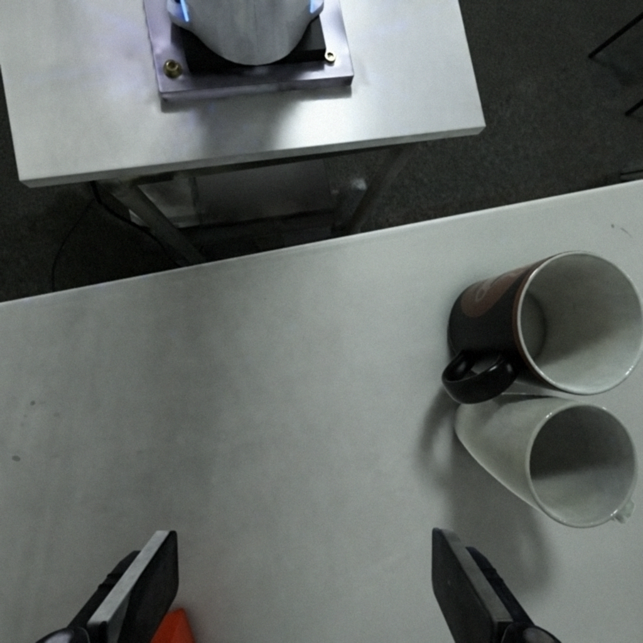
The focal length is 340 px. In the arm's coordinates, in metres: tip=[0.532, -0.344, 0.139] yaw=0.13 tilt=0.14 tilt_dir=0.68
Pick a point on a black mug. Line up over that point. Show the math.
Black mug: pixel (585, 333)
Going straight down, the gripper lands at: (293, 429)
Error right in the picture ≈ 0.217 m
Error up in the picture ≈ 0.077 m
Picture right, in the arm's axes = (cos(yaw), sin(yaw)) = (cos(0.13), sin(0.13)) = (0.992, 0.130)
Picture up, in the arm's axes = (-sin(yaw), cos(yaw)) = (-0.130, 0.992)
Move = error right * picture right + error up * picture up = 0.217 * (0.992, 0.130) + 0.077 * (-0.130, 0.992) = (0.205, 0.105) m
Goal = tip + move = (0.532, -0.344) + (0.205, 0.105) = (0.737, -0.239) m
Length of the move = sqrt(0.205^2 + 0.105^2) = 0.230 m
Lined up before the move (within 0.02 m)? 0.230 >= 0.02, so no
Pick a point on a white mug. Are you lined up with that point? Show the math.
White mug: pixel (589, 478)
Going straight down, the gripper lands at: (293, 429)
Error right in the picture ≈ 0.186 m
Error up in the picture ≈ -0.018 m
Picture right, in the arm's axes = (cos(yaw), sin(yaw)) = (cos(0.13), sin(0.13)) = (0.992, 0.130)
Picture up, in the arm's axes = (-sin(yaw), cos(yaw)) = (-0.130, 0.992)
Move = error right * picture right + error up * picture up = 0.186 * (0.992, 0.130) + (-0.018) * (-0.130, 0.992) = (0.187, 0.006) m
Goal = tip + move = (0.532, -0.344) + (0.187, 0.006) = (0.719, -0.338) m
Length of the move = sqrt(0.187^2 + 0.006^2) = 0.187 m
Lined up (within 0.02 m)? 0.187 >= 0.02, so no
